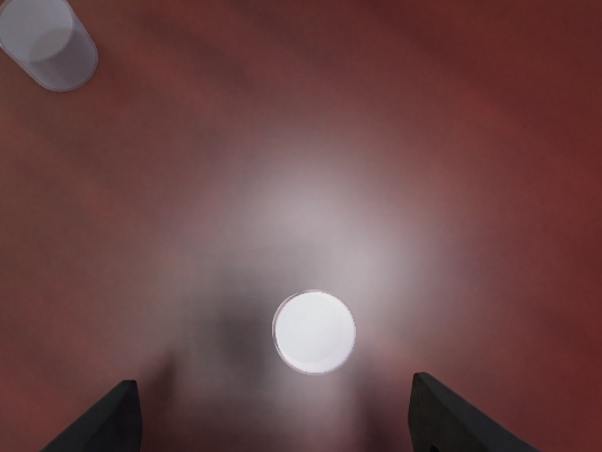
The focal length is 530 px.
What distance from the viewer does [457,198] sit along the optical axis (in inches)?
7.54

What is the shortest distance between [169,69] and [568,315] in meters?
0.165

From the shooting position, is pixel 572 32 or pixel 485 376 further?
pixel 572 32

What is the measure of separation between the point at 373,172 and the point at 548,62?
0.259 ft

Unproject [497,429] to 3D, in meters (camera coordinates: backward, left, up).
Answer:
(-0.086, -0.031, -0.033)

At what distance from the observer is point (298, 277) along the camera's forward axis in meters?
0.184

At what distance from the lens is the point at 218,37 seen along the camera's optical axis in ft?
0.638

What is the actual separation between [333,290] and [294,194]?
36mm

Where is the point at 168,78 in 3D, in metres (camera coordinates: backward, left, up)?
(-0.191, 0.048, 0.053)

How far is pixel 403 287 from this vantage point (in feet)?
0.609

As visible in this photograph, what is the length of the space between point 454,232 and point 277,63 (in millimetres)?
88

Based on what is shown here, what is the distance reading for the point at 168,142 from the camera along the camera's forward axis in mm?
188

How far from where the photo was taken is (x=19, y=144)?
0.604 feet

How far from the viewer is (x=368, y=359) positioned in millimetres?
181

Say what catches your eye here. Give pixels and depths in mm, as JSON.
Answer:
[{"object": "cylinder", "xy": [315, 323], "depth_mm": 158}]

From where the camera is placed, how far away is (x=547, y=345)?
0.186 m

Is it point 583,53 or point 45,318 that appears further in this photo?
point 583,53
